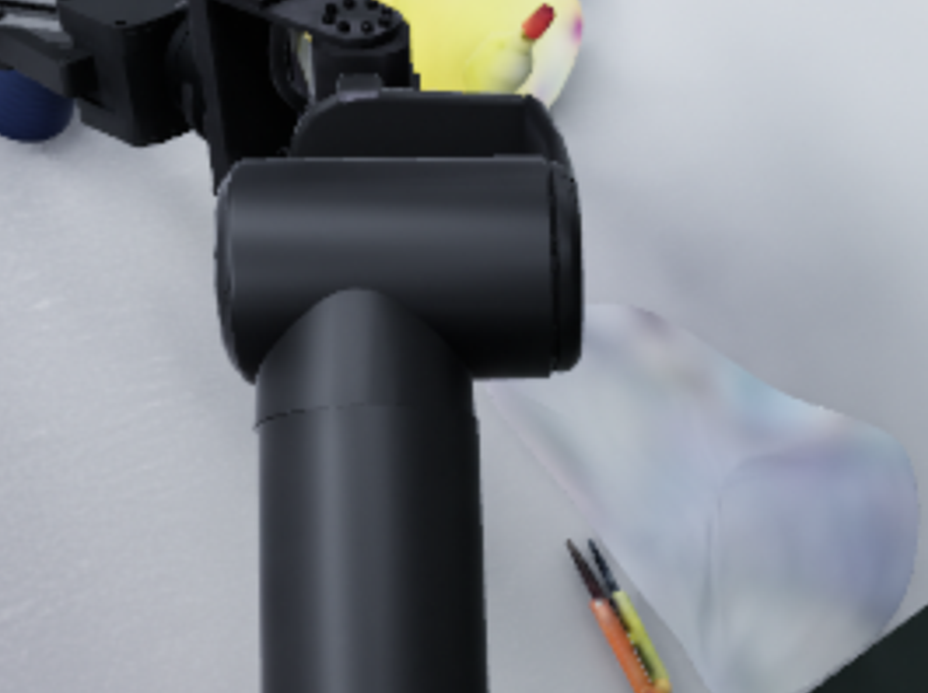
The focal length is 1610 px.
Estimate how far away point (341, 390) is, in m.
0.519
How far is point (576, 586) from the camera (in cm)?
91.8
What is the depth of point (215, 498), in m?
0.815
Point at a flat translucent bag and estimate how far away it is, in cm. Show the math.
Position in the image: (754, 495)
Opposite edges: (607, 304), (864, 645)
Span in pixels = √((864 − 607)² + (645 − 304)²) = 427 px
Physical span ≈ 27.0 cm
Depth = focal length × physical span ÷ span in pixels = 1610 × 27.0 ÷ 427 = 101.8 cm
